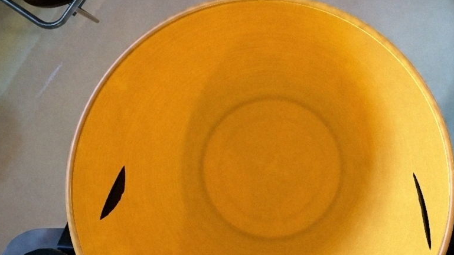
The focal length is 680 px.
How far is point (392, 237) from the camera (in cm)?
16.3
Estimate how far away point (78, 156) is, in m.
0.133
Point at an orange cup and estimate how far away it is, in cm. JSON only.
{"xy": [319, 105], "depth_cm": 21.4}
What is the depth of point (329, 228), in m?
0.211
